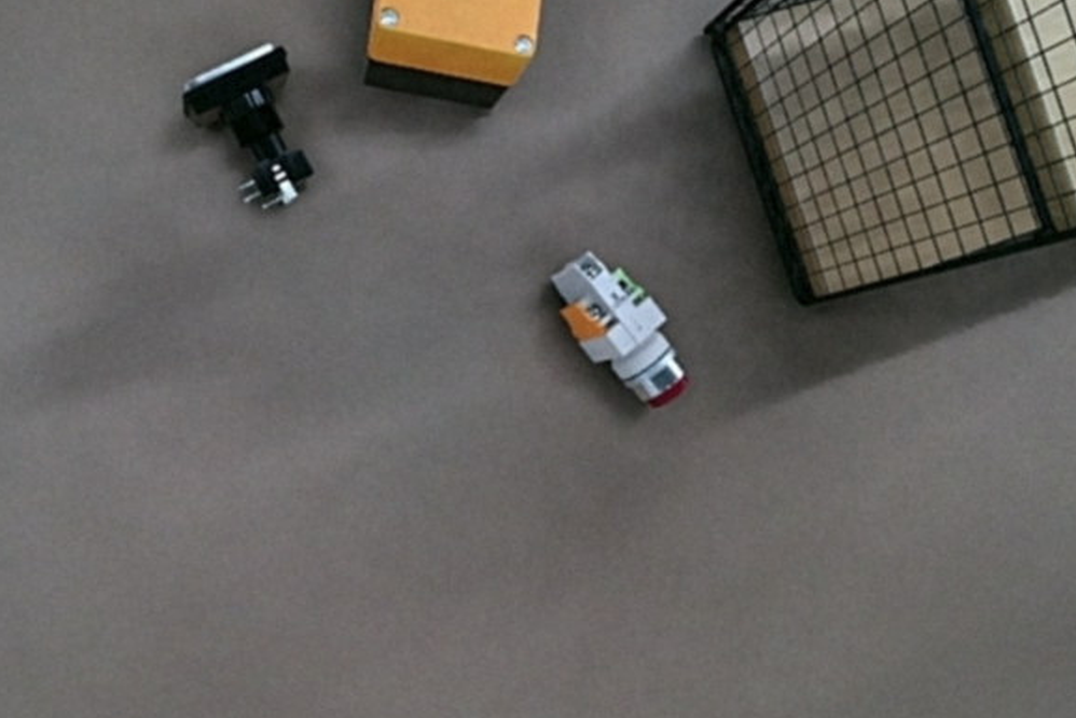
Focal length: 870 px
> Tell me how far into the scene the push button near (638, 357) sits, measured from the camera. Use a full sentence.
The push button near (638, 357) lies at roughly 419 millimetres from the camera.
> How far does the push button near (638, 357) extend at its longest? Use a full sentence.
At its longest, the push button near (638, 357) measures roughly 84 millimetres.
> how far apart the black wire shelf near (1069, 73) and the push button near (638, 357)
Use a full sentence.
A straight line from the black wire shelf near (1069, 73) to the push button near (638, 357) would be 192 millimetres long.
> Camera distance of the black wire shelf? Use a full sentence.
The black wire shelf appears at a camera distance of 314 millimetres.
